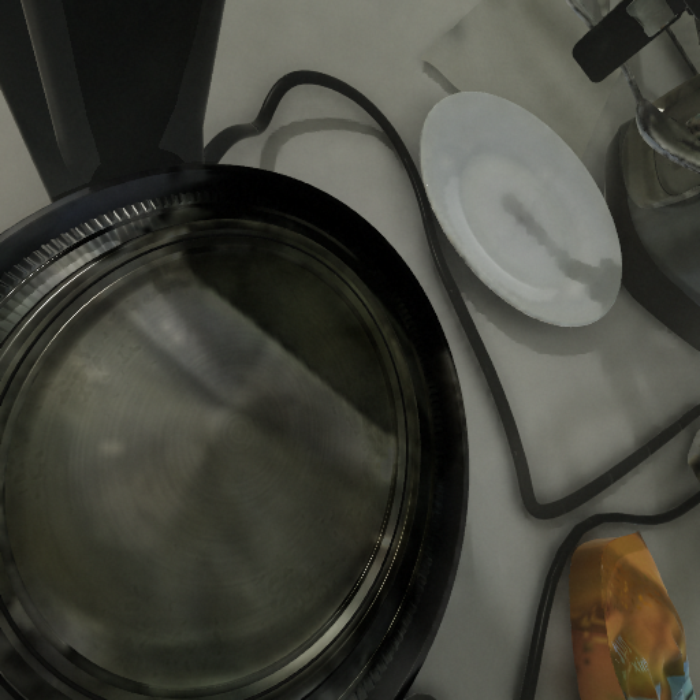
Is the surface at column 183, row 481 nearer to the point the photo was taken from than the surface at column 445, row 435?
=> Yes.
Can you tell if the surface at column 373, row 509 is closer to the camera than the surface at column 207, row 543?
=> No.
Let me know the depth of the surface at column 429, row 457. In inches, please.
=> 5.5 inches or so.
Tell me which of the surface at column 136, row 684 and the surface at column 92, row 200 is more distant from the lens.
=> The surface at column 92, row 200 is the more distant one.
